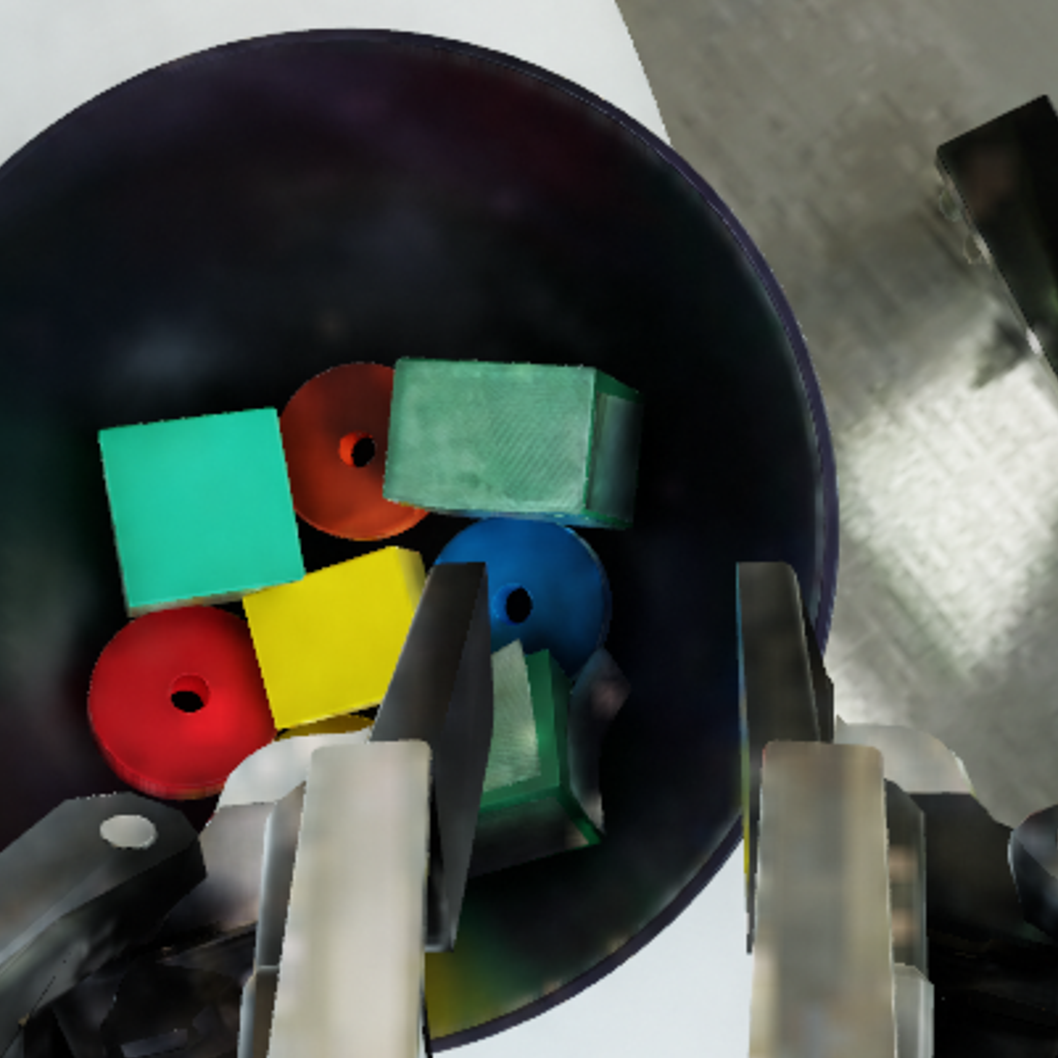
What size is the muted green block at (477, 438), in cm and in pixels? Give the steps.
Physical size ≈ 4.8 cm
Opposite edges: (388, 431), (640, 451)
Apparent size = √((640 - 388)² + (451 - 431)²) = 253 px
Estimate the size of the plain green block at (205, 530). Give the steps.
Physical size ≈ 3.6 cm
Opposite edges: (187, 416), (217, 603)
Apparent size = √((217 - 187)² + (603 - 416)²) = 189 px
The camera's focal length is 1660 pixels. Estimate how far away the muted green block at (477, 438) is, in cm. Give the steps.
Depth = focal length · physical size / apparent size = 1660 · 4.8 / 253 = 31.5 cm
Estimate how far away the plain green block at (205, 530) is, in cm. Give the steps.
Depth = focal length · physical size / apparent size = 1660 · 3.6 / 189 = 31.6 cm
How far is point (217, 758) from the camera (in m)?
0.311
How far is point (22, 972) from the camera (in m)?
0.119
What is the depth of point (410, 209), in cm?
32.3
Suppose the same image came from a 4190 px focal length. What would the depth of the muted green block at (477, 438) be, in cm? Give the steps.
Depth = focal length · physical size / apparent size = 4190 · 4.8 / 253 = 79.5 cm
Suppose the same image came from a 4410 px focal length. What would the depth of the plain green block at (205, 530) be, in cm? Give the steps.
Depth = focal length · physical size / apparent size = 4410 · 3.6 / 189 = 84.0 cm
